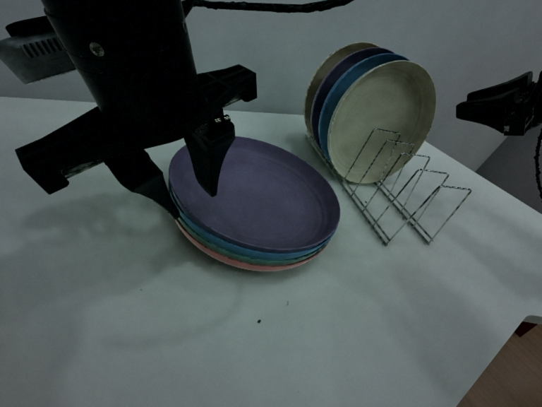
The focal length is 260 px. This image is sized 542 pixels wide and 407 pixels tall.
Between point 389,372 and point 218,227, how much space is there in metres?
0.204

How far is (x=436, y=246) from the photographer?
40.2 centimetres

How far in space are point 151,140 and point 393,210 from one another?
413 mm

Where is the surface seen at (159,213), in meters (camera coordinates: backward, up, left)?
(-0.294, -0.011, 0.125)

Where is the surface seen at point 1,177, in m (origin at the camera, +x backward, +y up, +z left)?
(-0.270, 0.027, 0.279)

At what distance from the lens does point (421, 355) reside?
0.829ft

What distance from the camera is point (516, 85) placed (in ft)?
1.176

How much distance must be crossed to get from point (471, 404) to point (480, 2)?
1.387 metres

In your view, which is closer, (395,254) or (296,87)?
(395,254)

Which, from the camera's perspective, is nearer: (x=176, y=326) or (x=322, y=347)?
(x=176, y=326)

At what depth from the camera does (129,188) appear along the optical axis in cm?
15.1

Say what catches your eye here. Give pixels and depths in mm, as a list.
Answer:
- green plate (183, 222): 245 mm
- pink plate (238, 265): 244 mm

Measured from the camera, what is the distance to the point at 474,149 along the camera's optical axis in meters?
1.594

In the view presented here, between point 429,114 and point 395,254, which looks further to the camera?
point 429,114

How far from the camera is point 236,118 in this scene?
1.801 ft

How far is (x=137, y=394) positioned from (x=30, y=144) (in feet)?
0.540

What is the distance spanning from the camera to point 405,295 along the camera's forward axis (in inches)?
12.04

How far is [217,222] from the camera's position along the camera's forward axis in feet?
0.878
